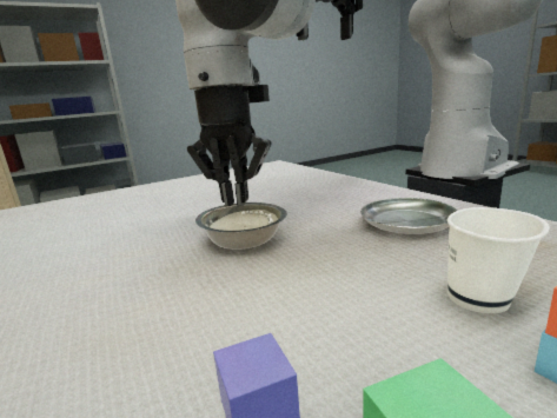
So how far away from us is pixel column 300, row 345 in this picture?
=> 29 centimetres
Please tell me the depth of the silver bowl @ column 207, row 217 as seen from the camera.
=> 53 centimetres
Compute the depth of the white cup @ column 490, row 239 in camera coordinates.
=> 27 centimetres
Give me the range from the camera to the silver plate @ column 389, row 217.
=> 56 centimetres
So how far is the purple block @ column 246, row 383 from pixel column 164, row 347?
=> 16 centimetres
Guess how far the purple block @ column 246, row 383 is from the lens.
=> 16 centimetres
